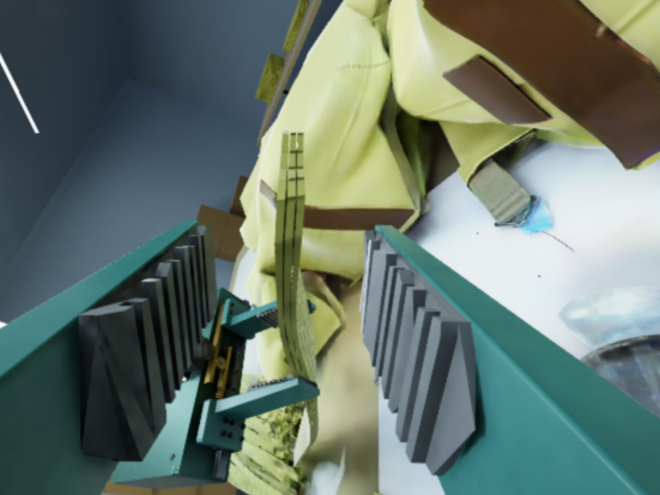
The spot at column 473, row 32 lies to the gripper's right.
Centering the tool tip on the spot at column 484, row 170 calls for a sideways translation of 20.4 cm right.
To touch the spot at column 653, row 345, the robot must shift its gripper 17.9 cm right, 6.3 cm down and 5.4 cm forward.
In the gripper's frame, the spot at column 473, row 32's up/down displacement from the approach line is 8.4 cm up.
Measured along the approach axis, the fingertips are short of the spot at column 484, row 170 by 25.7 cm.
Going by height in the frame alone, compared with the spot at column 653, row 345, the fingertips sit higher.
